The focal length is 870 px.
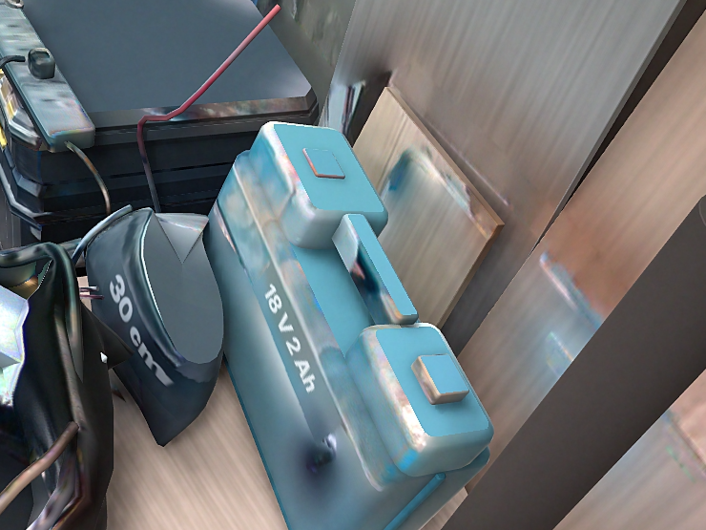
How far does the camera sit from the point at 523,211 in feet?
3.292

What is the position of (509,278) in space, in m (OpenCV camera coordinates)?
(0.190, 0.016, 1.049)

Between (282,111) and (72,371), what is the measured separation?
0.667m

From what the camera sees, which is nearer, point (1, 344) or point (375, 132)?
point (1, 344)

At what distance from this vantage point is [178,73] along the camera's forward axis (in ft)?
4.203

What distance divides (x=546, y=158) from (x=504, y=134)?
6.6cm

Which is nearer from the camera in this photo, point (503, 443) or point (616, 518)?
point (616, 518)

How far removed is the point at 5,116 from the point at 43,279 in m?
0.430

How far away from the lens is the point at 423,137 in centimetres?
107.8

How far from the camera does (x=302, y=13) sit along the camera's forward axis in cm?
148.6

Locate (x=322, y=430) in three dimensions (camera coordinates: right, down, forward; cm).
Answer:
(-3.0, 16.4, 86.1)

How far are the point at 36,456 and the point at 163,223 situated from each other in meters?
0.364

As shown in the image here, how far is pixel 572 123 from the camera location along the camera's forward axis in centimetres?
91.4

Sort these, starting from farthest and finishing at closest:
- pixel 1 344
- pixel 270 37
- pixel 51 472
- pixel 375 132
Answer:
pixel 270 37, pixel 375 132, pixel 1 344, pixel 51 472

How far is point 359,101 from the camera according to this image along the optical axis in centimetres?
120.0

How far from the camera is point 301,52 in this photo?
1.506 meters

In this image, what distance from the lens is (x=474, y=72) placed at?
1.010 m
